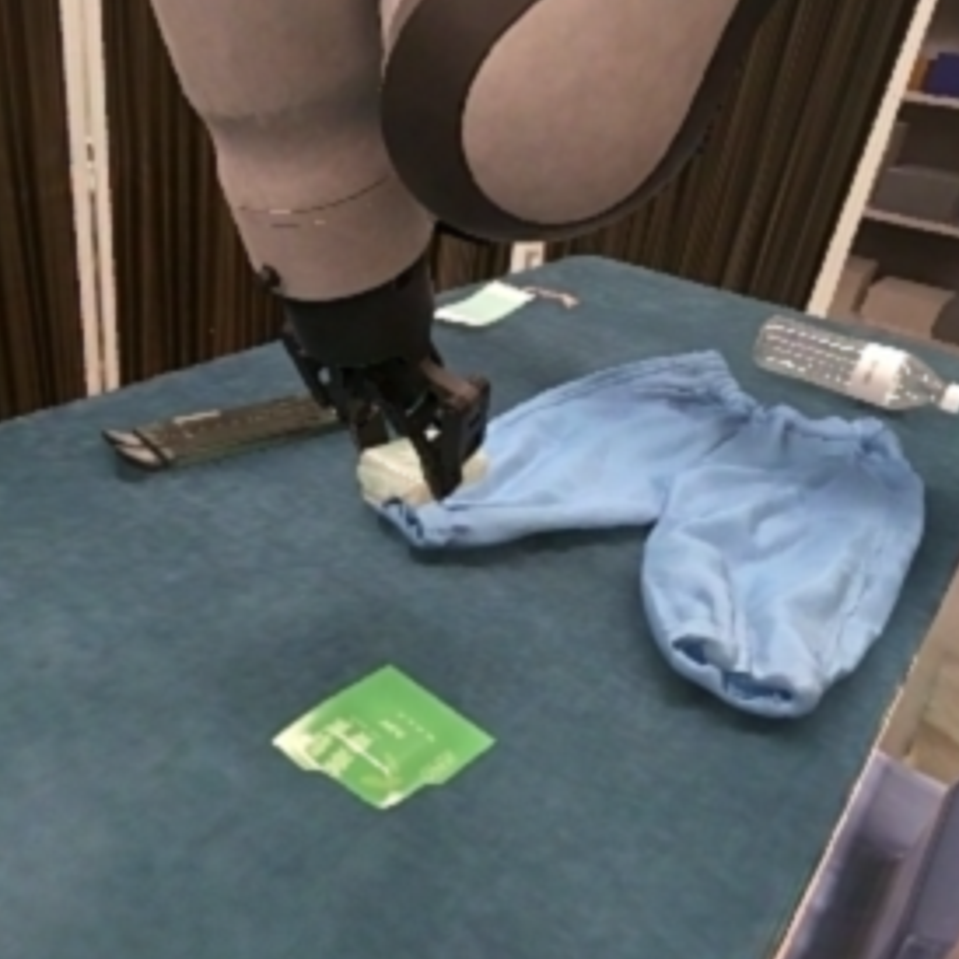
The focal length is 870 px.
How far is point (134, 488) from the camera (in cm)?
70.1
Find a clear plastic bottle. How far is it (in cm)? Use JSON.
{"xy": [890, 390], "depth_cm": 97.3}
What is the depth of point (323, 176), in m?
0.343
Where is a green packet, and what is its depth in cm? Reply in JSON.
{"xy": [372, 740], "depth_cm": 48.1}
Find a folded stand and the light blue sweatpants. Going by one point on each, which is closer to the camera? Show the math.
Folded stand: at (211, 442), depth ≈ 74.7 cm
Light blue sweatpants: at (757, 551), depth ≈ 67.3 cm
Depths: 67.3 < 74.7
Answer: light blue sweatpants
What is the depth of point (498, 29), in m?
0.229
